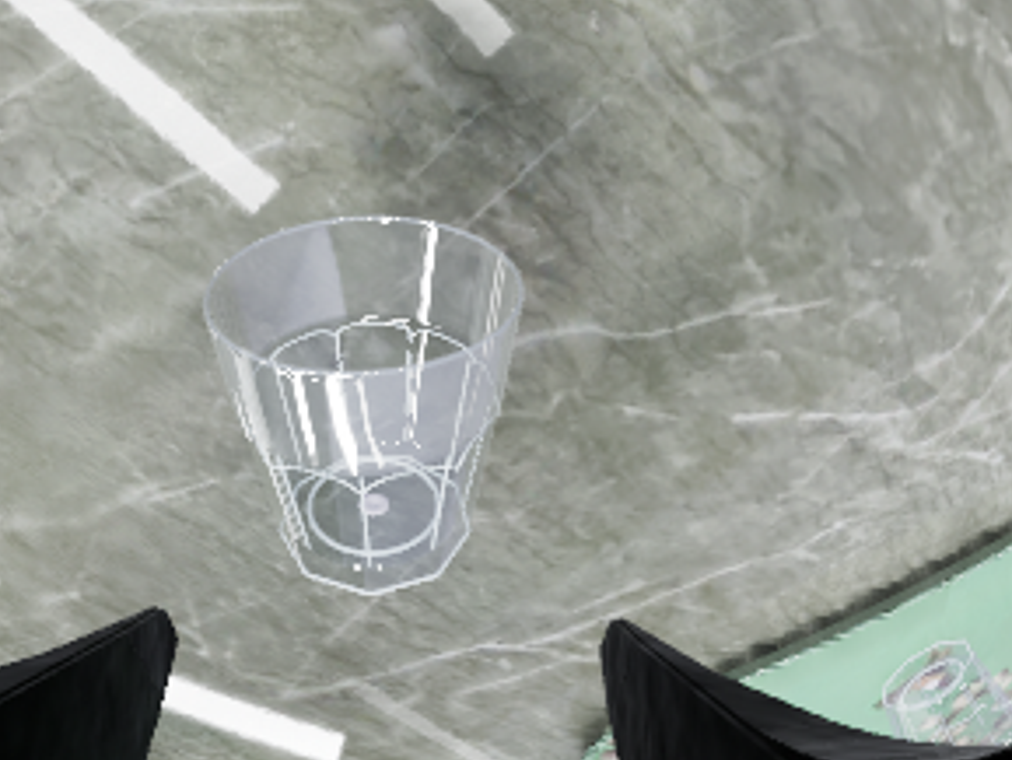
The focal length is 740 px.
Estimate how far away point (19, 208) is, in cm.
21.3
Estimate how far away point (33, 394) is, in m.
0.255
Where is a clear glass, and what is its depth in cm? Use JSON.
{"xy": [411, 320], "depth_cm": 23.5}
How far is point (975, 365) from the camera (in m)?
0.241
